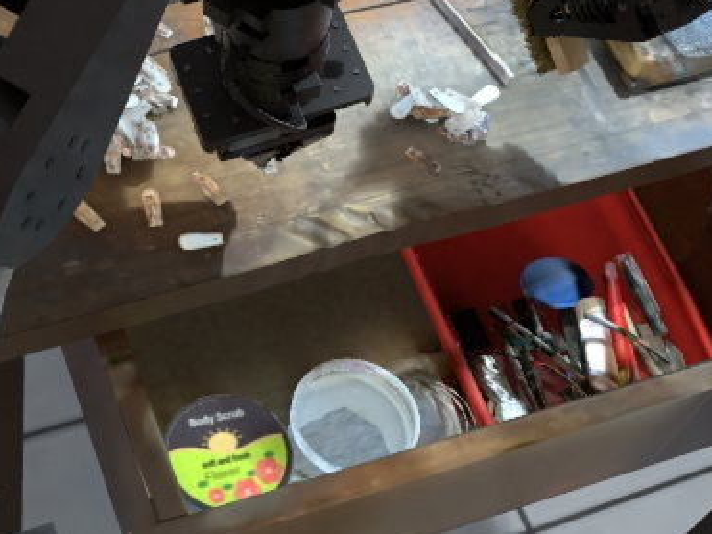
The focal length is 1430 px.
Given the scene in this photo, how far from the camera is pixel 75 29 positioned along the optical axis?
42.3cm

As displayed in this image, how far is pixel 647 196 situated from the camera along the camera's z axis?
3.842ft

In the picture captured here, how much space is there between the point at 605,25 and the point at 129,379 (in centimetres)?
36.2

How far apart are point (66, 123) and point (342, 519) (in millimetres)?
528

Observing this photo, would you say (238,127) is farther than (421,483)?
No

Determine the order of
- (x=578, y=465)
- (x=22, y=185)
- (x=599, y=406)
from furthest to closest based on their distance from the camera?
(x=578, y=465), (x=599, y=406), (x=22, y=185)

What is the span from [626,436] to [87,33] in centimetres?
66.7

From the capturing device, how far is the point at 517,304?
1.128 m

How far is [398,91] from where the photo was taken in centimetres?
99.2

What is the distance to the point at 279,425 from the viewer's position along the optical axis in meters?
0.956

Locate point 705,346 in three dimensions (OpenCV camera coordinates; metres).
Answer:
(0.269, 0.061, 1.115)

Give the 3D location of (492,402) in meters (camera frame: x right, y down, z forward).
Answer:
(0.101, 0.101, 1.071)

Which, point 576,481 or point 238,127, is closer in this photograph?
point 238,127

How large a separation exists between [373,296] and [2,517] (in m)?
0.548

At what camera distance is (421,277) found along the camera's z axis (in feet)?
3.586

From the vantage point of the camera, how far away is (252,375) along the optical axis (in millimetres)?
1055

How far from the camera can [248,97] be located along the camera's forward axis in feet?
2.541
